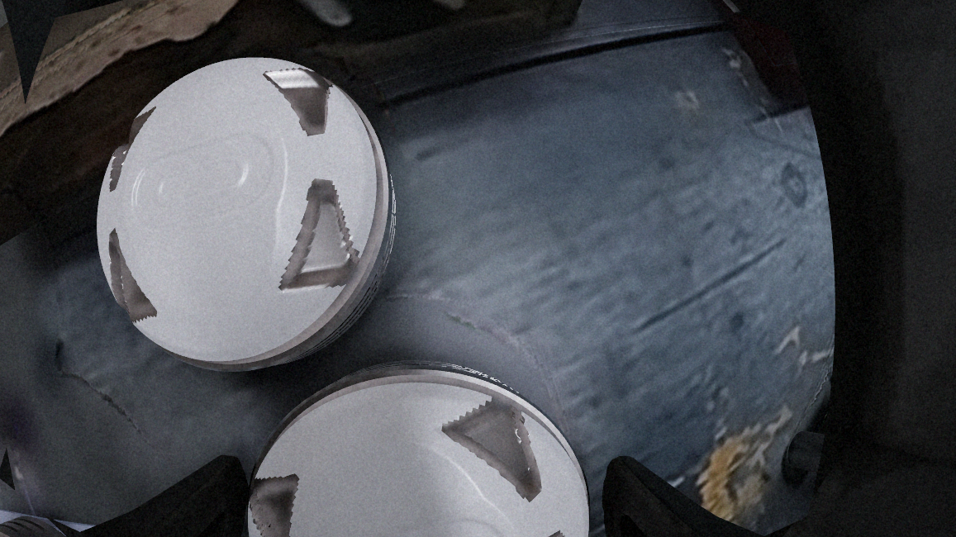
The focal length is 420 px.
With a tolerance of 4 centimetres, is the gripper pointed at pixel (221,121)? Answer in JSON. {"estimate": false}
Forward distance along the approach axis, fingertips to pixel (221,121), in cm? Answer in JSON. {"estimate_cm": 2}
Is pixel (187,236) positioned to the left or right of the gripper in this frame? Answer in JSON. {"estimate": "left"}
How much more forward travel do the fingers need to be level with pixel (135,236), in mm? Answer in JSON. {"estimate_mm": 8}
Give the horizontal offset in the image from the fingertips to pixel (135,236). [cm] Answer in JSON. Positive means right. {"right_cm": -6}
